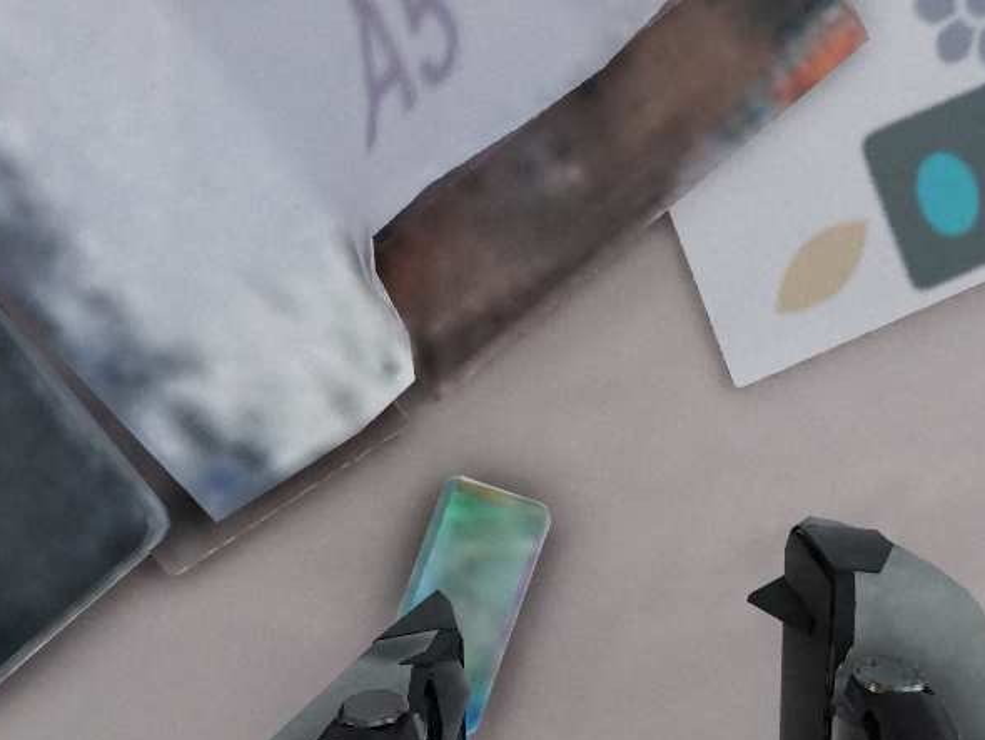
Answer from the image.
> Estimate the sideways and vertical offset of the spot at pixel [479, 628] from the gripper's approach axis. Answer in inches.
The in-plane displacement from the gripper axis to the spot at pixel [479, 628] amounts to 1.2 in to the left and 0.6 in down.
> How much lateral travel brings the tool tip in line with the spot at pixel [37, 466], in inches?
The lateral shift required before the jaws line up with the spot at pixel [37, 466] is 4.8 in to the left.
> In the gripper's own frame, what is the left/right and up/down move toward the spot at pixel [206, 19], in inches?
To line the gripper up with the spot at pixel [206, 19] in its own frame, it should move 3.3 in to the left and 4.5 in up.
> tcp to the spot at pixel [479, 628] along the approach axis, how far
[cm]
The approach-axis offset between the TCP and the spot at pixel [479, 628] is 4.0 cm.
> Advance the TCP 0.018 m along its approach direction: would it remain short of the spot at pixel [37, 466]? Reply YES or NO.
YES
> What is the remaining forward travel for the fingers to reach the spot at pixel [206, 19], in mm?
In the pointing direction, the distance still to close between the jaws and the spot at pixel [206, 19] is 49 mm.
